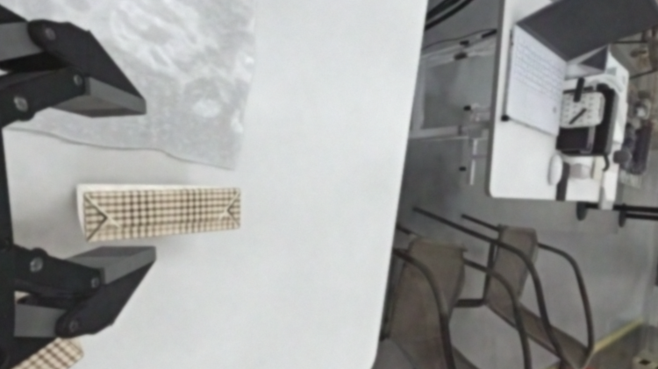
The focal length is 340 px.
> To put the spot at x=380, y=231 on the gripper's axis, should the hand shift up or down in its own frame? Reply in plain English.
To aim directly at the spot at x=380, y=231, the end effector must shift, in its own frame, down.
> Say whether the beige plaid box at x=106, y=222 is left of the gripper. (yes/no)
Yes
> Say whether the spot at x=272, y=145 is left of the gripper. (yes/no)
No
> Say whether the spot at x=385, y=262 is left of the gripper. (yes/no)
No
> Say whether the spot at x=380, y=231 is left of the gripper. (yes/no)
No
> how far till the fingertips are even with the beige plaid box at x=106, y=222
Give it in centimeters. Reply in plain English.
Counting only the direction the gripper points, the beige plaid box at x=106, y=222 is ahead of the jaw tips by 3.7 centimeters.
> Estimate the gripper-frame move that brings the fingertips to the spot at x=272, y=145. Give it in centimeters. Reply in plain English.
Measured from the fingertips in the gripper frame, the spot at x=272, y=145 lies 2.8 centimeters right, 3.8 centimeters up and 24.1 centimeters forward.
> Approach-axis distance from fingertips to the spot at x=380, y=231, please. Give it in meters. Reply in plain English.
For the fingertips to be even with the spot at x=380, y=231, the arm must advance 0.372 meters.
